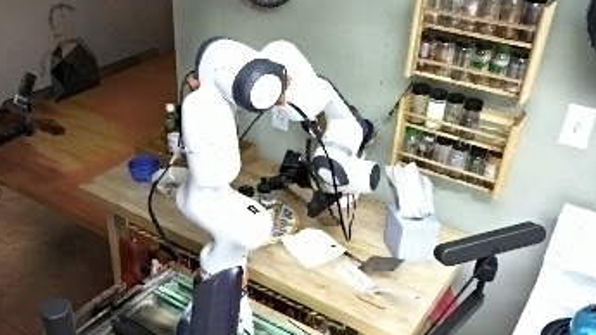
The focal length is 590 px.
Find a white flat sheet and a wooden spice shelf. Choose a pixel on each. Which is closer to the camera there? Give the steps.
White flat sheet: at (313, 252), depth ~ 173.3 cm
Wooden spice shelf: at (539, 49), depth ~ 144.5 cm
Compare the depths: 144.5 < 173.3
Closer: wooden spice shelf
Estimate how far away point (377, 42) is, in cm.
174.0
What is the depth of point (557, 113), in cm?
154.3
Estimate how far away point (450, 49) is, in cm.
156.3
